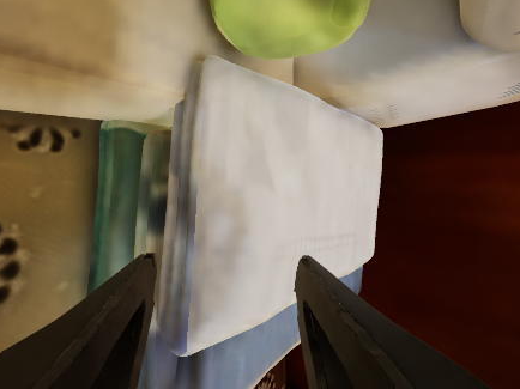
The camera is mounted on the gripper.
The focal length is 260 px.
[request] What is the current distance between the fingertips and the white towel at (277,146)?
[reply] 6.8 cm, roughly.
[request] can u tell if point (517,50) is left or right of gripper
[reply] Going by the photo, right.
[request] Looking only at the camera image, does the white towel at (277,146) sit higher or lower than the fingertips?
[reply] In the camera image, the white towel at (277,146) appears higher than the fingertips.
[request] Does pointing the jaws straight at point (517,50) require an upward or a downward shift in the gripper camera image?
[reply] It has to go up to point at point (517,50).
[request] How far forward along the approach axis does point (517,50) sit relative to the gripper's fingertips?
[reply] That'd be 7.6 cm.
